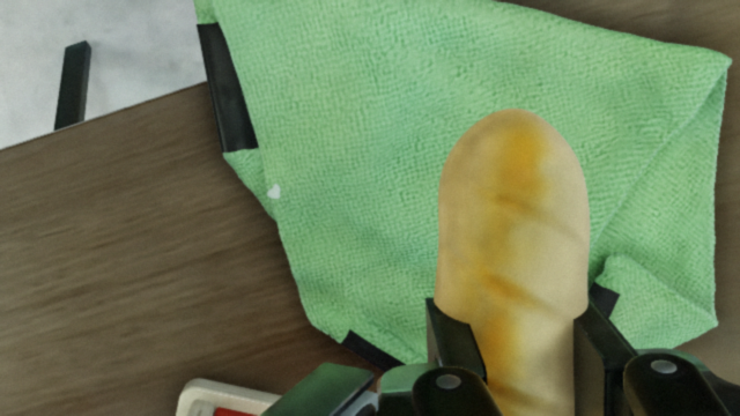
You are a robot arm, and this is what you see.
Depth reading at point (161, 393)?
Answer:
About 319 millimeters
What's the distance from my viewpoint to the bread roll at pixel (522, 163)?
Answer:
About 136 millimeters
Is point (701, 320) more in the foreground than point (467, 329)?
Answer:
No
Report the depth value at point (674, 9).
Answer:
About 276 millimeters
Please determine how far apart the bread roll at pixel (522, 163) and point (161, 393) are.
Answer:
About 234 millimeters
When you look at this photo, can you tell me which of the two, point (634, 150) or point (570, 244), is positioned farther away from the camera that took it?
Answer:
Point (634, 150)
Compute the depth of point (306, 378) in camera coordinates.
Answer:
About 117 millimeters
